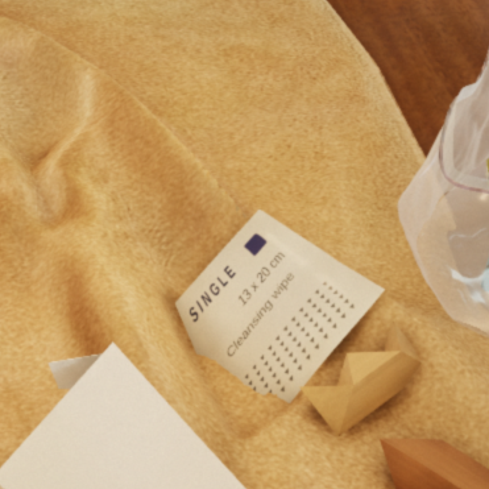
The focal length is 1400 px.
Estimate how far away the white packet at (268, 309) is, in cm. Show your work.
Physical size ≈ 7.4 cm
Opposite edges: (221, 366), (320, 248)
Size in pixels = sqrt((320 - 221)^2 + (366 - 248)^2) = 154 px
Distance = focal length * physical size / size in pixels = 1400 * 7.4 / 154 = 67.3 cm
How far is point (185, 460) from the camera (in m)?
0.515
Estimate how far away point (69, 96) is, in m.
0.780
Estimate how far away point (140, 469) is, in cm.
51.9
